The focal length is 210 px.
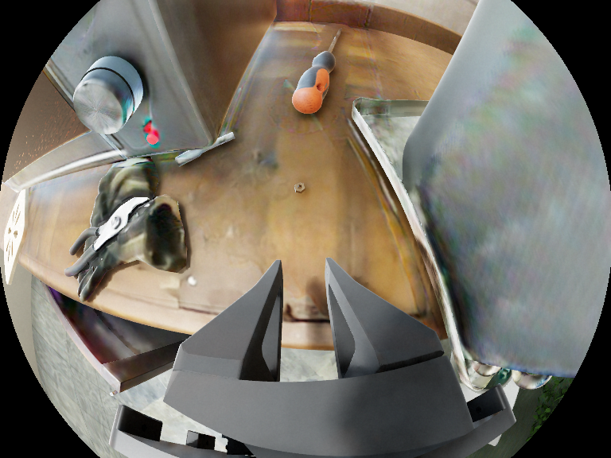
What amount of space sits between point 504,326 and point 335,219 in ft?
0.444

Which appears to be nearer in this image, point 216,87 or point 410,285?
point 216,87

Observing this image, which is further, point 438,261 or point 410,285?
point 410,285

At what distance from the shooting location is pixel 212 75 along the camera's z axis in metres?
0.103

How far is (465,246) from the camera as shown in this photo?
0.306 feet

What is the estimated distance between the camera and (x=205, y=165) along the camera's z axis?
169mm

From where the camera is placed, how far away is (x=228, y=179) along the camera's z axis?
0.166 metres

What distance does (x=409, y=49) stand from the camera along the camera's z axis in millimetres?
250

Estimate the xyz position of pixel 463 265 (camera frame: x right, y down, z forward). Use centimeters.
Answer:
(9.0, 2.1, 9.7)

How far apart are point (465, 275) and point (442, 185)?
54 mm

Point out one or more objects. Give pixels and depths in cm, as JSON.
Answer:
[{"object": "camouflage cloth", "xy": [153, 231], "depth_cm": 12.7}, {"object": "grey handled pliers", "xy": [107, 232], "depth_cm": 13.2}]

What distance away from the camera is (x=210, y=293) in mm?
141

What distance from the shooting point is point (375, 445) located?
0.024m

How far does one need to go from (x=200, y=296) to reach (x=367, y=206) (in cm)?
14.8

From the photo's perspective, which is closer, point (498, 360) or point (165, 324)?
point (498, 360)

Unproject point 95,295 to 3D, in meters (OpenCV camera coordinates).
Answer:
(-0.208, 0.066, 0.129)

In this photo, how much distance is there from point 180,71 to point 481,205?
16.5cm

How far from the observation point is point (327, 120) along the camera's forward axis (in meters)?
0.186
